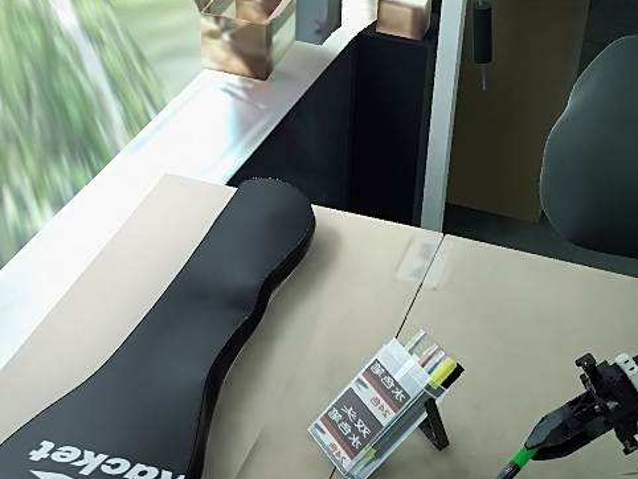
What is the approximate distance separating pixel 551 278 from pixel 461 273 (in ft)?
0.36

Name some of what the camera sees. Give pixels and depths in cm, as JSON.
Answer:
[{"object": "small box", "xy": [407, 19], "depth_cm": 258.6}, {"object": "black racket bag", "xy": [172, 367], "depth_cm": 138.0}, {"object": "open carton", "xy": [256, 12], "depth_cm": 257.8}]

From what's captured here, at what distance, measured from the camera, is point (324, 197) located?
2728mm

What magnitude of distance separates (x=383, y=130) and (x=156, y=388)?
57.92 inches

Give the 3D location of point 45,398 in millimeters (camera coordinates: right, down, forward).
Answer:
(-292, 170, 1392)

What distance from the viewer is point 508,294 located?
154.8cm

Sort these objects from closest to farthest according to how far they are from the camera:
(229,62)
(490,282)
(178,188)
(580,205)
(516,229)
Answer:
(490,282) → (178,188) → (580,205) → (229,62) → (516,229)

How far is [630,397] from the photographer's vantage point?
3.686ft

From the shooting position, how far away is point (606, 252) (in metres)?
2.04

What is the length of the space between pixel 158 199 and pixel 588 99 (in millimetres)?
728

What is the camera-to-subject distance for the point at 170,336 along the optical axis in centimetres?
142.1

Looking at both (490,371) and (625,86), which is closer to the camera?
(490,371)

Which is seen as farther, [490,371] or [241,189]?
[241,189]

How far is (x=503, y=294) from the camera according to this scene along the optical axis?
154.8 cm

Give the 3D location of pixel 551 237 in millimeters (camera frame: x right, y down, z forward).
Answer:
(521, -4, 2908)

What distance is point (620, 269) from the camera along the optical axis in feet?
9.27

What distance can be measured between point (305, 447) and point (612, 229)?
0.81 m

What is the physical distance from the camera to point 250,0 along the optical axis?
101.02 inches
